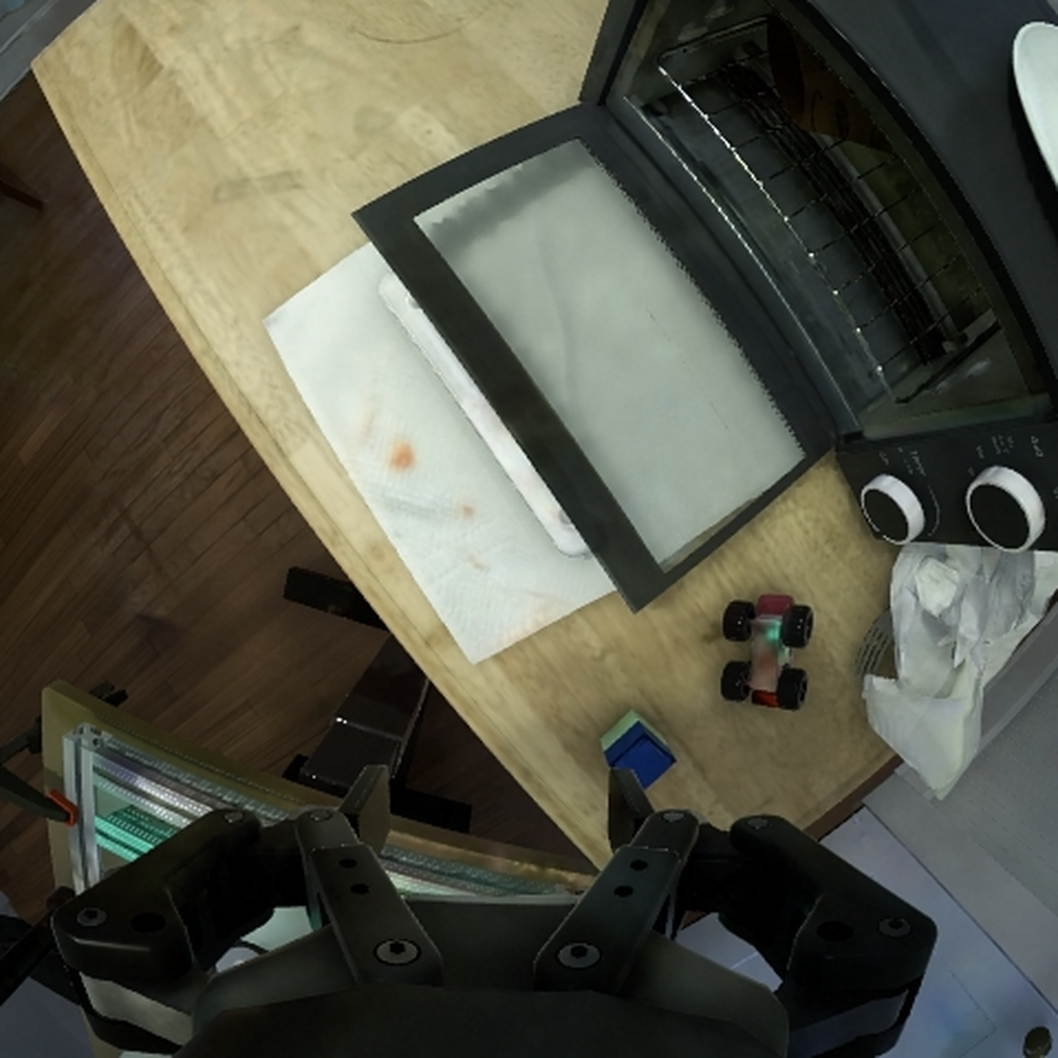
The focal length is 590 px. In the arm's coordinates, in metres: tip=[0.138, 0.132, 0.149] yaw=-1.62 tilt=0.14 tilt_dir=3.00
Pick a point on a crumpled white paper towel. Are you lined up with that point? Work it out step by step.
Crumpled white paper towel: at (935, 735)
Where the gripper would land: (506, 617)
Offset right in the picture: about 0.316 m
Offset up in the picture: about -0.090 m
Picture right, in the arm's axes = (cos(yaw), sin(yaw)) = (cos(-1.62), sin(-1.62)) = (-0.049, -0.999)
Picture up, in the arm's axes = (-sin(yaw), cos(yaw)) = (0.999, -0.049)
Move = offset right * picture right + offset up * picture up = 0.316 * (-0.049, -0.999) + (-0.090) * (0.999, -0.049) = (-0.105, -0.311) m
New position = tip + move = (0.138, 0.132) + (-0.105, -0.311) = (0.033, -0.179) m
Length of the move = sqrt((-0.105)^2 + (-0.311)^2) = 0.328 m
Lined up (within 0.02 m)? 0.328 >= 0.02, so no
